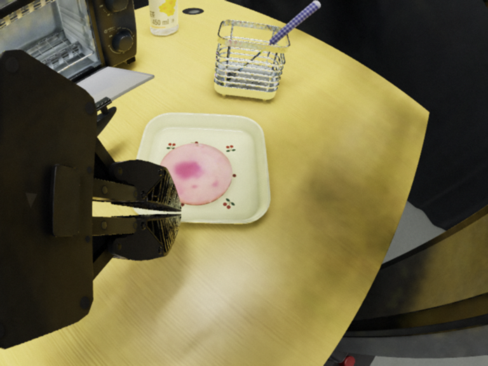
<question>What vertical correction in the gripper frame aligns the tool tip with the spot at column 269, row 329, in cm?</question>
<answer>down: 11.6 centimeters</answer>
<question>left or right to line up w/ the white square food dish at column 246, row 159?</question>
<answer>right</answer>
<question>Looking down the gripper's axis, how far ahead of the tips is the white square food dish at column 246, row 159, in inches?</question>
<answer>4.4 inches</answer>
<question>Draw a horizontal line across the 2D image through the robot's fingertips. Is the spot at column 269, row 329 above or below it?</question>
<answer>below</answer>
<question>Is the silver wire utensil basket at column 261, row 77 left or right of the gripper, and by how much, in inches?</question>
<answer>right: 2.2 inches</answer>
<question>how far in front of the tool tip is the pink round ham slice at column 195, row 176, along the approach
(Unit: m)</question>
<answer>0.078 meters</answer>
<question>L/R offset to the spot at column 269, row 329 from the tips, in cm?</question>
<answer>right: 7.5 centimeters</answer>
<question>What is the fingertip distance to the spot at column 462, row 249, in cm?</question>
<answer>30.1 centimeters</answer>
